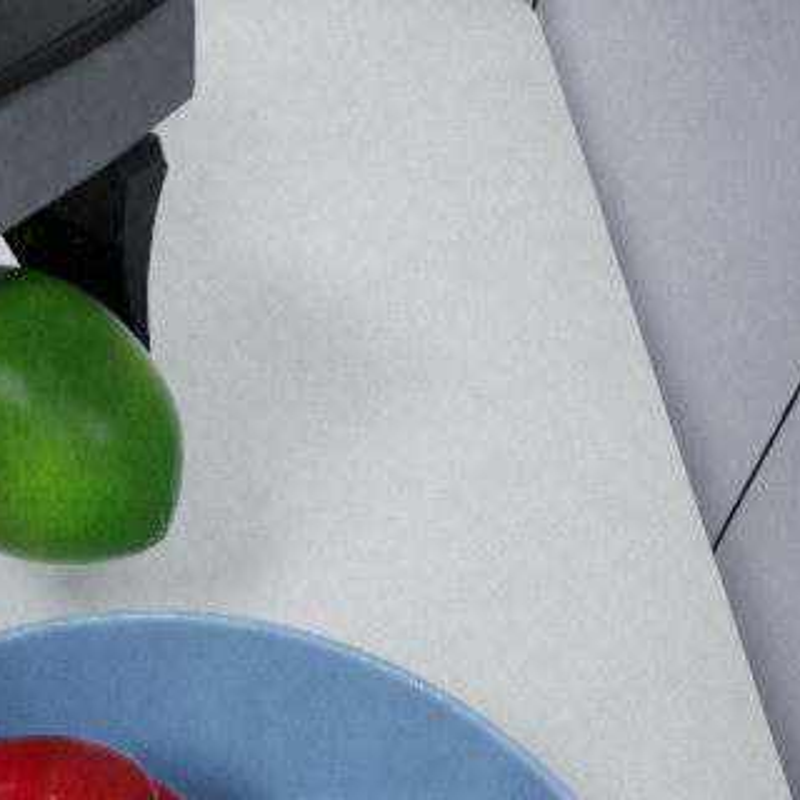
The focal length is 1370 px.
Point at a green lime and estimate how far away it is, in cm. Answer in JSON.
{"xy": [101, 456], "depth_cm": 32.0}
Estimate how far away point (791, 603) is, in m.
0.425
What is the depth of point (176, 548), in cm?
44.9
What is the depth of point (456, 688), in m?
0.420
